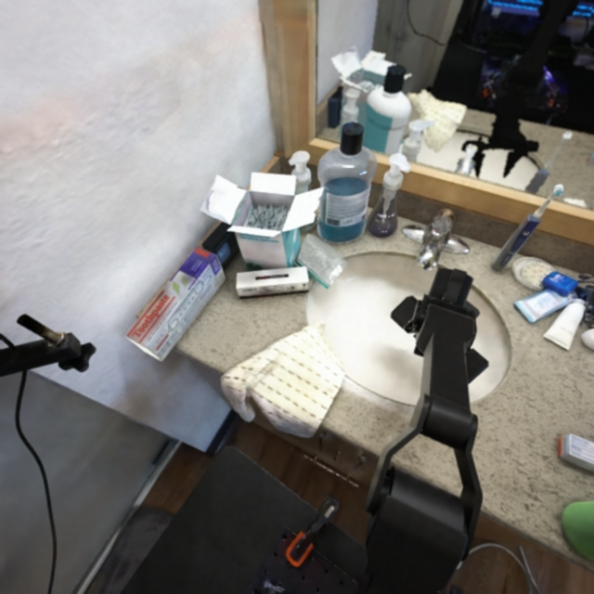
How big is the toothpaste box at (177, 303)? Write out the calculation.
Actual size ≈ 22.8 cm
Edge pixels: (142, 349), (216, 254)
Apparent size = √((216 - 142)² + (349 - 254)²) = 120 px
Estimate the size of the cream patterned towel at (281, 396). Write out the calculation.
Actual size ≈ 24.2 cm
Edge pixels: (244, 419), (341, 360)
Apparent size = √((341 - 244)² + (419 - 360)²) = 114 px
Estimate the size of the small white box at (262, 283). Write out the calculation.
Actual size ≈ 15.2 cm
Edge pixels: (236, 286), (308, 279)
Apparent size = √((308 - 236)² + (286 - 279)²) = 72 px
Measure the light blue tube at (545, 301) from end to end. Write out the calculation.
Actual size ≈ 9.0 cm
Edge pixels: (522, 313), (561, 294)
Apparent size = √((561 - 522)² + (313 - 294)²) = 43 px
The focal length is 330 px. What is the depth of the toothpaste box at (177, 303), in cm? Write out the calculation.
Distance from the camera = focal length × actual size / apparent size = 330 × 22.8 / 120 = 62.7 cm
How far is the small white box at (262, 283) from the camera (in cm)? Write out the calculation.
Distance from the camera = focal length × actual size / apparent size = 330 × 15.2 / 72 = 69.7 cm
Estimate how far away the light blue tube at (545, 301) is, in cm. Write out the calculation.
Distance from the camera = focal length × actual size / apparent size = 330 × 9.0 / 43 = 69.1 cm
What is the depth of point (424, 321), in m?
0.450
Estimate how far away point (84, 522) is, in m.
1.006
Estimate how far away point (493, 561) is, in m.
1.124
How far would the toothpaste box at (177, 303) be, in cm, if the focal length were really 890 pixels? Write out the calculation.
Distance from the camera = focal length × actual size / apparent size = 890 × 22.8 / 120 = 169.1 cm
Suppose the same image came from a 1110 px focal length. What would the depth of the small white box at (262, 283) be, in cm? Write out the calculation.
Distance from the camera = focal length × actual size / apparent size = 1110 × 15.2 / 72 = 234.3 cm
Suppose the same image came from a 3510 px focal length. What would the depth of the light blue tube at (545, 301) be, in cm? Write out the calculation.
Distance from the camera = focal length × actual size / apparent size = 3510 × 9.0 / 43 = 734.7 cm
